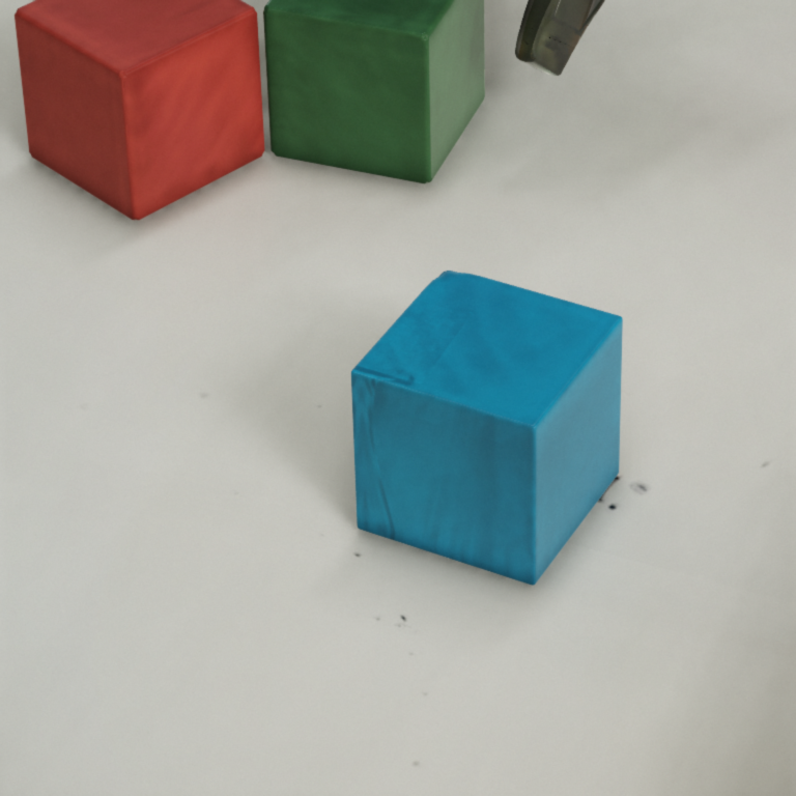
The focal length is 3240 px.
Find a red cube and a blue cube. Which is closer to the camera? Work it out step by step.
Red cube: pixel (125, 101), depth ≈ 88.8 cm
Blue cube: pixel (462, 395), depth ≈ 76.5 cm
Comparison: 76.5 < 88.8
Closer: blue cube
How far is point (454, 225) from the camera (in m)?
0.909
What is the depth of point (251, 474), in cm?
82.3
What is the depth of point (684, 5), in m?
1.001
